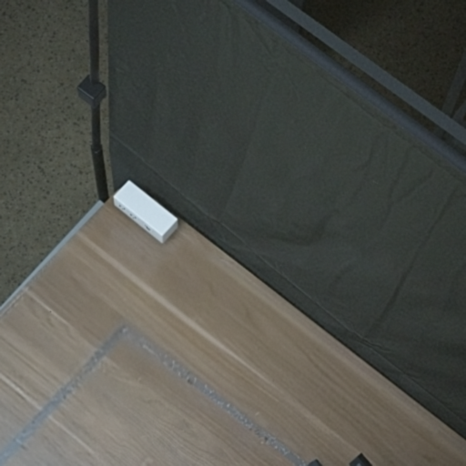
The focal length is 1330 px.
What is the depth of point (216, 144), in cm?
248.2
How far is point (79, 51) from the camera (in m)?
3.935
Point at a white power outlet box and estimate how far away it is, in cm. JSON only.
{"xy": [167, 221], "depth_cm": 275.8}
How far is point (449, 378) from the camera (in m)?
2.525
